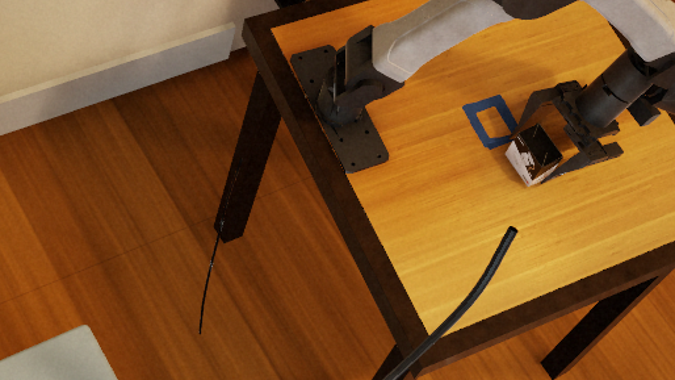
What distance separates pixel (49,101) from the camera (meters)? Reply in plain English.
Depth: 2.06 metres.
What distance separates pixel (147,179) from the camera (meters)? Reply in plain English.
Depth: 2.09 metres.
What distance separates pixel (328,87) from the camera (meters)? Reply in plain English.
Depth: 1.49 metres.
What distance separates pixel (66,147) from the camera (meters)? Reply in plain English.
Depth: 2.08 metres.
